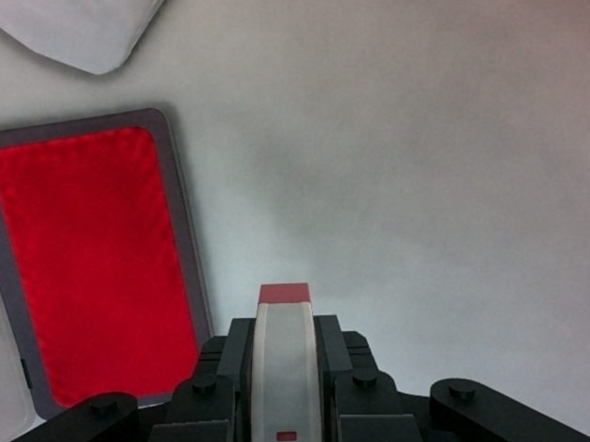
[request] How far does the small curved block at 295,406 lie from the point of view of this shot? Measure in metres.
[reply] approx. 0.121m
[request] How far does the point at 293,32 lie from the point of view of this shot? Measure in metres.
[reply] approx. 0.217m
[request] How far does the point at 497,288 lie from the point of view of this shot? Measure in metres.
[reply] approx. 0.237m
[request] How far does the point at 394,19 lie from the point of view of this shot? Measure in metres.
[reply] approx. 0.216m
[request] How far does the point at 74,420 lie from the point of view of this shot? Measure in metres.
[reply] approx. 0.099m
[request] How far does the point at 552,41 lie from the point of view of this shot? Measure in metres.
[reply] approx. 0.218m
